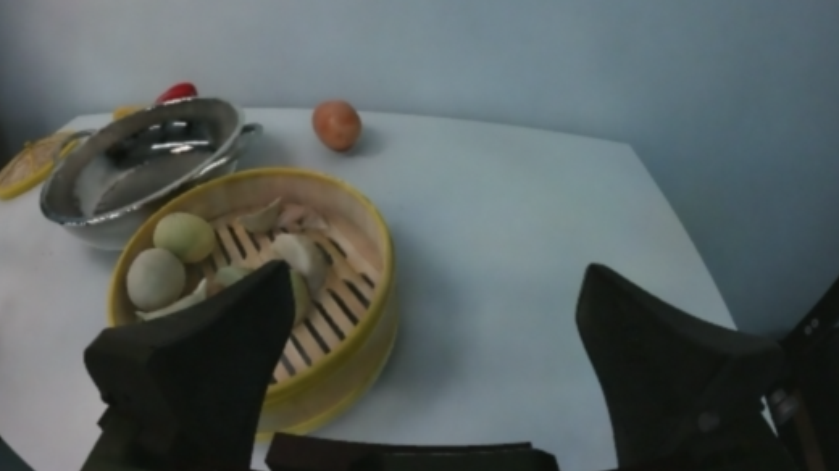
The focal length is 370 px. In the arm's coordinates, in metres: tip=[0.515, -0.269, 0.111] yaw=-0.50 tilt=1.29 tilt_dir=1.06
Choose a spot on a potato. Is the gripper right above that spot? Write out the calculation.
Potato: pixel (341, 133)
Where the gripper would land: (419, 427)
Offset right in the image ≈ -0.105 m
Offset up in the image ≈ 0.314 m
Image right, in the arm's axes = (cos(yaw), sin(yaw)) = (cos(-0.50), sin(-0.50)) = (0.878, -0.479)
Image up, in the arm's axes = (-sin(yaw), cos(yaw)) = (0.479, 0.878)
Move = offset right * image right + offset up * image up = -0.105 * (0.878, -0.479) + 0.314 * (0.479, 0.878) = (0.058, 0.326) m
Target = tip + move = (0.515, -0.269) + (0.058, 0.326) = (0.573, 0.057) m
Length of the move = sqrt(0.058^2 + 0.326^2) = 0.331 m
Lined up (within 0.02 m)? 0.331 >= 0.02, so no
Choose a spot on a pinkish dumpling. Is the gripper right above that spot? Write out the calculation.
Pinkish dumpling: pixel (300, 215)
Where the gripper would land: (419, 427)
Offset right in the image ≈ -0.109 m
Offset up in the image ≈ 0.159 m
Image right, in the arm's axes = (cos(yaw), sin(yaw)) = (cos(-0.50), sin(-0.50)) = (0.878, -0.479)
Image up, in the arm's axes = (-sin(yaw), cos(yaw)) = (0.479, 0.878)
Move = offset right * image right + offset up * image up = -0.109 * (0.878, -0.479) + 0.159 * (0.479, 0.878) = (-0.020, 0.192) m
Target = tip + move = (0.515, -0.269) + (-0.020, 0.192) = (0.495, -0.077) m
Length of the move = sqrt((-0.020)^2 + 0.192^2) = 0.193 m
Lined up (within 0.02 m)? 0.193 >= 0.02, so no
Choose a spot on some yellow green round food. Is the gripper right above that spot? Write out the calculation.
Yellow green round food: pixel (175, 228)
Where the gripper would land: (419, 427)
Offset right in the image ≈ -0.193 m
Offset up in the image ≈ 0.097 m
Image right, in the arm's axes = (cos(yaw), sin(yaw)) = (cos(-0.50), sin(-0.50)) = (0.878, -0.479)
Image up, in the arm's axes = (-sin(yaw), cos(yaw)) = (0.479, 0.878)
Move = offset right * image right + offset up * image up = -0.193 * (0.878, -0.479) + 0.097 * (0.479, 0.878) = (-0.123, 0.178) m
Target = tip + move = (0.515, -0.269) + (-0.123, 0.178) = (0.392, -0.091) m
Length of the move = sqrt((-0.123)^2 + 0.178^2) = 0.216 m
Lined up (within 0.02 m)? 0.216 >= 0.02, so no
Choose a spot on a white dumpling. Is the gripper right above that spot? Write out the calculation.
White dumpling: pixel (310, 268)
Where the gripper would land: (419, 427)
Offset right in the image ≈ -0.083 m
Offset up in the image ≈ 0.095 m
Image right, in the arm's axes = (cos(yaw), sin(yaw)) = (cos(-0.50), sin(-0.50)) = (0.878, -0.479)
Image up, in the arm's axes = (-sin(yaw), cos(yaw)) = (0.479, 0.878)
Move = offset right * image right + offset up * image up = -0.083 * (0.878, -0.479) + 0.095 * (0.479, 0.878) = (-0.027, 0.123) m
Target = tip + move = (0.515, -0.269) + (-0.027, 0.123) = (0.488, -0.146) m
Length of the move = sqrt((-0.027)^2 + 0.123^2) = 0.126 m
Lined up (within 0.02 m)? 0.126 >= 0.02, so no
